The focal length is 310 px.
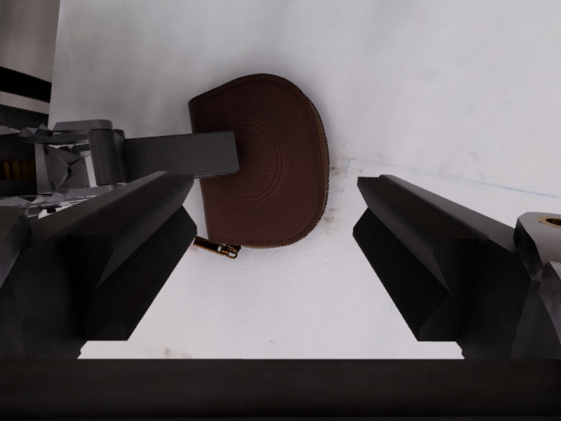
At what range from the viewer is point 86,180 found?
0.187 metres

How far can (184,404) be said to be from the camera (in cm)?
2.2

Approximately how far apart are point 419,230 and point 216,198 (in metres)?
0.159

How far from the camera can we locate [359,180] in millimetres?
101

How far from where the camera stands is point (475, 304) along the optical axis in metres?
0.054

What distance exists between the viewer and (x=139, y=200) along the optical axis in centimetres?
7.2

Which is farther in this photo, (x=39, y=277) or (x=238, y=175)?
(x=238, y=175)

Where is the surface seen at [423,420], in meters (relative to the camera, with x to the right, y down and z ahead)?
(0.009, 0.014, 0.020)

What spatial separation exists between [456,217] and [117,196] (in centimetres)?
7.4

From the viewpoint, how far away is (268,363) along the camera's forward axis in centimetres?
2.5

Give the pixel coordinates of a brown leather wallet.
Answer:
[273, 194]

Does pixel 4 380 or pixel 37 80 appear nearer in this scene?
pixel 4 380

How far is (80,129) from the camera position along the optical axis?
132 millimetres

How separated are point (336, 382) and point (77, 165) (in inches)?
7.86

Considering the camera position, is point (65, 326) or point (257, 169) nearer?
point (65, 326)

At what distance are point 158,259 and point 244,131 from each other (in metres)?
0.129

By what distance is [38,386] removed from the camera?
2.3 cm

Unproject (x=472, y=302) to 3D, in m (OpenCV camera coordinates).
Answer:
(0.034, 0.016, 0.055)
